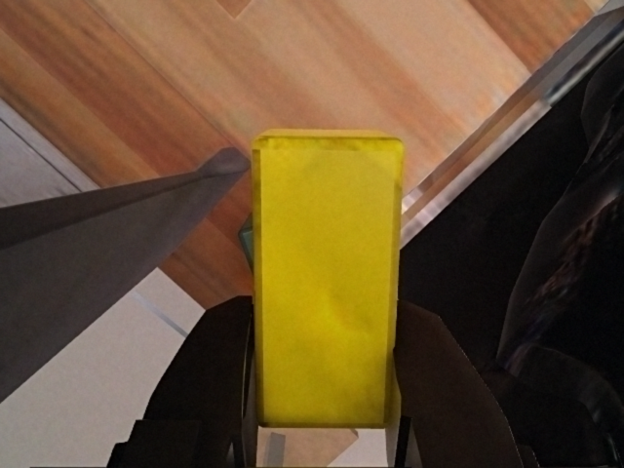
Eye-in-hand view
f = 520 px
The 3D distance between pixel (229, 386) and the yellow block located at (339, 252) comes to 3.2 cm.
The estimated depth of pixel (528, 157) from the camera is 52.6 cm.
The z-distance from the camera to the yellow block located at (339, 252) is 9.9 cm.
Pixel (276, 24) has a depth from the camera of 18.2 cm.
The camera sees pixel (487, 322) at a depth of 40.0 cm.
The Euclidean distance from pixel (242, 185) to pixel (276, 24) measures 5.8 cm.
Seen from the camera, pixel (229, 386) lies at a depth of 9.3 cm.
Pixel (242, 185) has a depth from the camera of 19.4 cm.
